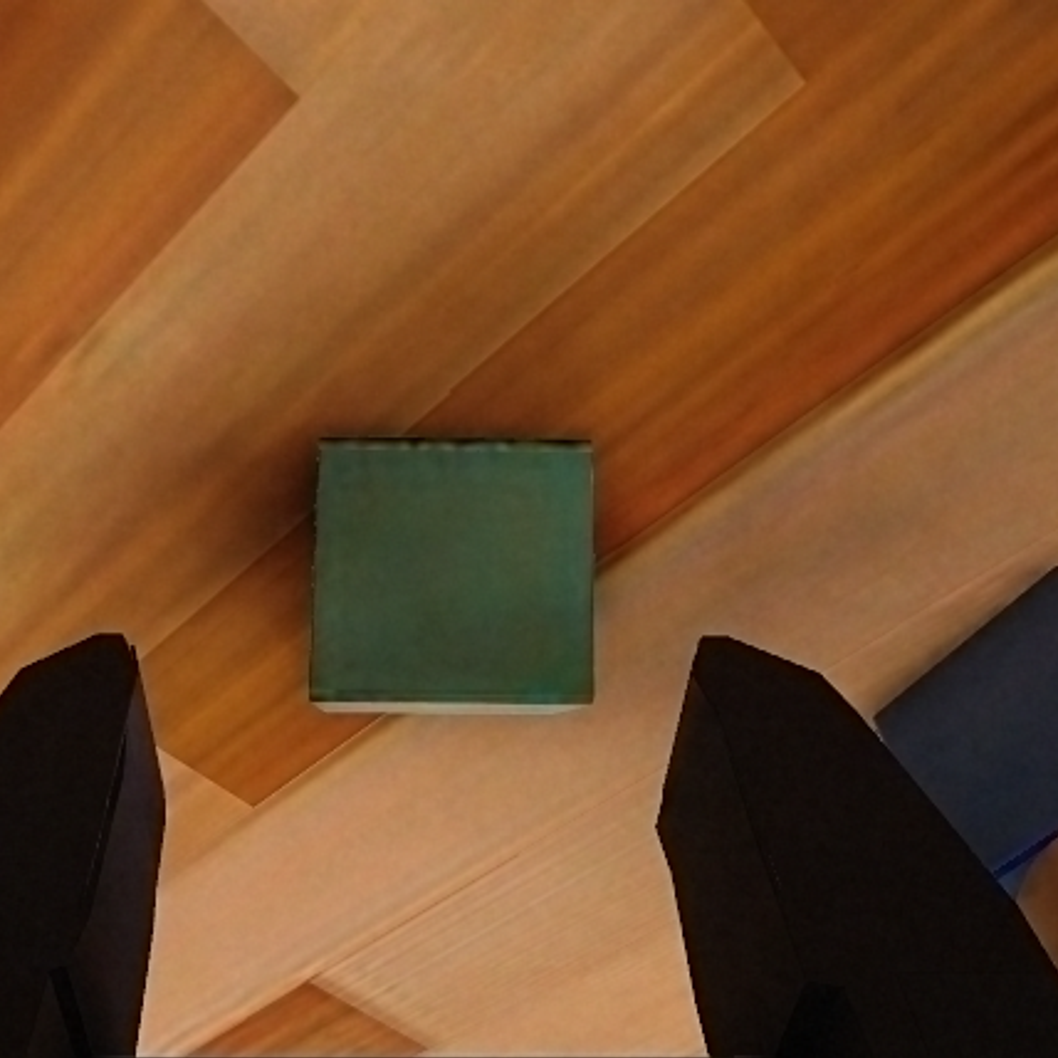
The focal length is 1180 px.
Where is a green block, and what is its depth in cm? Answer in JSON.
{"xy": [461, 596], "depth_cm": 12.2}
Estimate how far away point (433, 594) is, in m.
0.122
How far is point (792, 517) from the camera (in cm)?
13.1
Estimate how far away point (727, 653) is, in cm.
10.8
